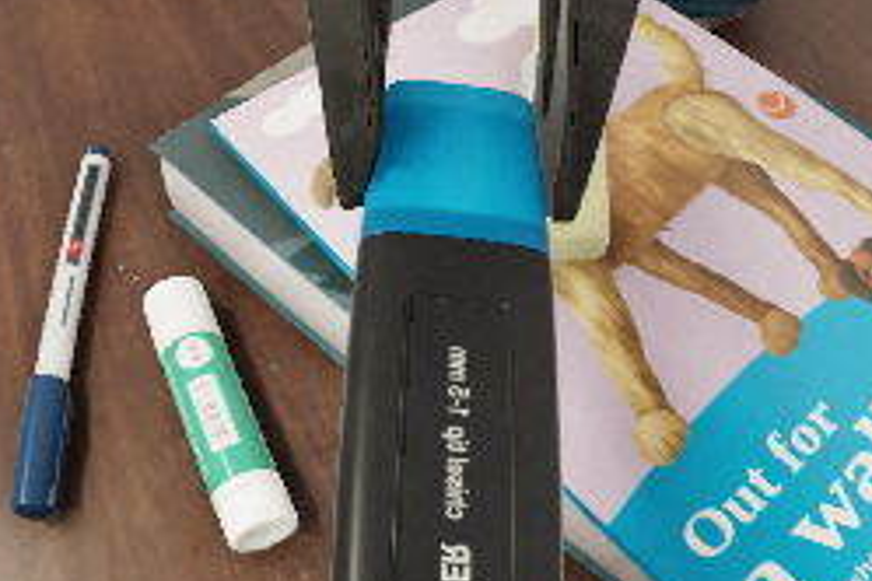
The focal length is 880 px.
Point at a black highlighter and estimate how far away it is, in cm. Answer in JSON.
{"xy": [418, 491], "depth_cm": 9.3}
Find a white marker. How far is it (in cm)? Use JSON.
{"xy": [71, 295], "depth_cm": 25.5}
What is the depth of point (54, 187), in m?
0.297
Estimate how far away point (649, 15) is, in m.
0.296
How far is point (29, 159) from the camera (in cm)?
30.5
